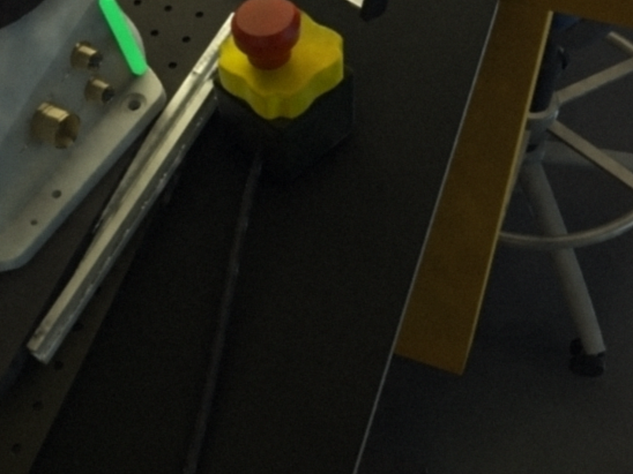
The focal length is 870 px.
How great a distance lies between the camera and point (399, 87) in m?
0.604

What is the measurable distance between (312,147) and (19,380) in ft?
0.740

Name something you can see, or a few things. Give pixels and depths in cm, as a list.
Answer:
- stop button (304, 105): 51.1 cm

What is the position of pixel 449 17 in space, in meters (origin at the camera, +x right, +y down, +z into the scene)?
(0.097, -0.159, 0.634)

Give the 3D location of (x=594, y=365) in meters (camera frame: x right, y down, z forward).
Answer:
(0.458, 0.211, 1.477)

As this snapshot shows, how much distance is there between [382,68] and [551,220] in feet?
3.142

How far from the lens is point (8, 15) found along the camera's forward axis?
0.451 metres

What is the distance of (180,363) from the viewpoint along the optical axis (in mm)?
510

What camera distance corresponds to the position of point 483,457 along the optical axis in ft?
4.811

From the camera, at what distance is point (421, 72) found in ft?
2.001

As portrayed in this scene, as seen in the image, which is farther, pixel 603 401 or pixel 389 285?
pixel 603 401

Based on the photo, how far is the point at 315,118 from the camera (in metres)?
0.532

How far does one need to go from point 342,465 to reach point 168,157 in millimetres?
216

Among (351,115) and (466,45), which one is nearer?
(351,115)

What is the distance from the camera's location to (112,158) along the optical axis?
0.534m

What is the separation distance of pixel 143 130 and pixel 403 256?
0.181 m

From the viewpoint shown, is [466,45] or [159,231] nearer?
[159,231]

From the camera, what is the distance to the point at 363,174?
569mm
